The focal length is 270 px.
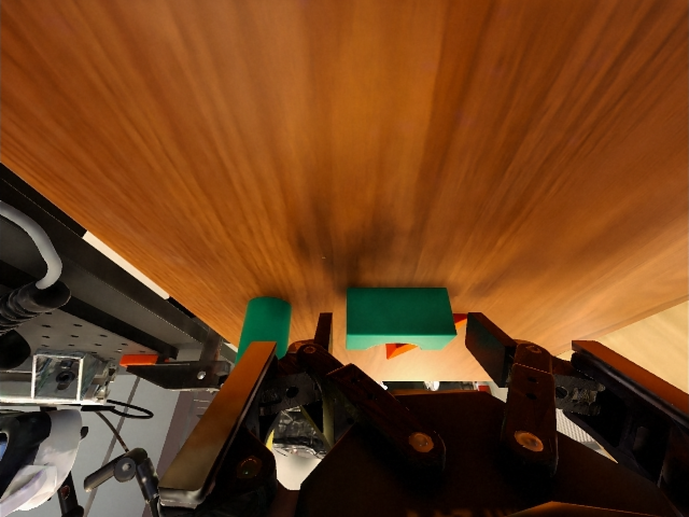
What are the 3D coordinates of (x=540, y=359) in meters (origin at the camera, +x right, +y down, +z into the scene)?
(0.075, 0.039, 0.104)

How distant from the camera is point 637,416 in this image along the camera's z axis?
8.4 cm

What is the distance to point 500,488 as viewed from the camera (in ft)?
0.198

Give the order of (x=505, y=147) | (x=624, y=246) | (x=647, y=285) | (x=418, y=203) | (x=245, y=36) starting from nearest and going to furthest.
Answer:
(x=245, y=36) < (x=505, y=147) < (x=418, y=203) < (x=624, y=246) < (x=647, y=285)

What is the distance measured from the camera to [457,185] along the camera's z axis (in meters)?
0.098

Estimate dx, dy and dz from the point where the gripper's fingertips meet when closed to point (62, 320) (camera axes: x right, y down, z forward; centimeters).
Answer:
(-24.0, 0.8, 3.4)

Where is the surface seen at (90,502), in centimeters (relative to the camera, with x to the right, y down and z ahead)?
(-96.1, 92.5, 103.3)

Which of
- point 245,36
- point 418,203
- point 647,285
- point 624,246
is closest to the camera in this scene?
point 245,36

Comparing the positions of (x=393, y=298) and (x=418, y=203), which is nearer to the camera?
(x=418, y=203)

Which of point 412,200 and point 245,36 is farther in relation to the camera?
point 412,200

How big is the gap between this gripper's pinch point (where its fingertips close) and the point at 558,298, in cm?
10.7

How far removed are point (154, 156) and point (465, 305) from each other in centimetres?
18.5

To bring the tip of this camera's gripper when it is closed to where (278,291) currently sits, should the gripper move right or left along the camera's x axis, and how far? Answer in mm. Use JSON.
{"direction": "left", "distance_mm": 73}

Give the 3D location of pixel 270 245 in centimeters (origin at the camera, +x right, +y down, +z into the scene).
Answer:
(-3.5, -0.6, 12.8)

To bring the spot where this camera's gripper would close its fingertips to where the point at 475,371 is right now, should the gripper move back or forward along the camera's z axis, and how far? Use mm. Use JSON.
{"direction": "forward", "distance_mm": 193}

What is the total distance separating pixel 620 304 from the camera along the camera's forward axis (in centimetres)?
18.2

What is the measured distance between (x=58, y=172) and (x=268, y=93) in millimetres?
83

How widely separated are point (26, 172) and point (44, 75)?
45mm

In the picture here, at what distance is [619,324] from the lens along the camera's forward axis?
0.702ft

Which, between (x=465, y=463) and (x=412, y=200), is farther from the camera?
(x=412, y=200)

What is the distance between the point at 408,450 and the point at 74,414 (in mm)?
486

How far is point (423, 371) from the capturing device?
36.2 cm

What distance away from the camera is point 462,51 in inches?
2.52

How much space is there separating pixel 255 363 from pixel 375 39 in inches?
3.98

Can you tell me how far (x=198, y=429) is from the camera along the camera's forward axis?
0.069 meters

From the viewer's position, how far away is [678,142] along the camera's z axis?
83 millimetres

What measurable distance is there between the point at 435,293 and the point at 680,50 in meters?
0.121
